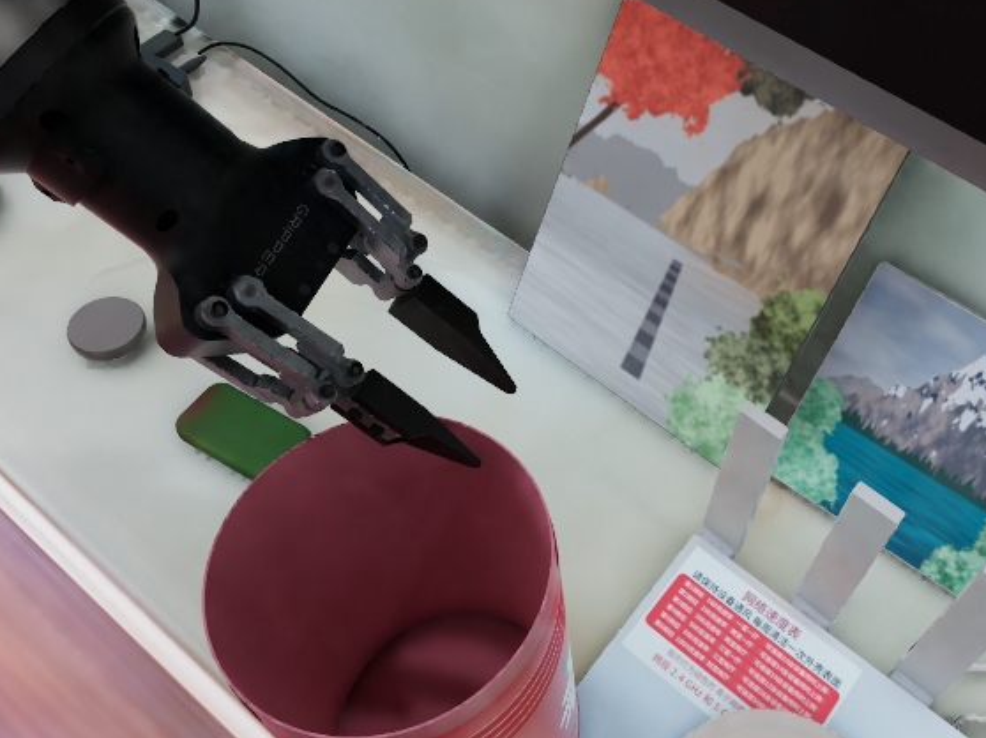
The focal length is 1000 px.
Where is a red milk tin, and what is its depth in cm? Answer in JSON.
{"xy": [338, 574], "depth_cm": 47.5}
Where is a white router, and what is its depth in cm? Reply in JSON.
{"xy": [720, 657], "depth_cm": 55.3}
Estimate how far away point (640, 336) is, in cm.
65.5
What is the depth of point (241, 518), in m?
0.39
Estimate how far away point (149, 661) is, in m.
0.96
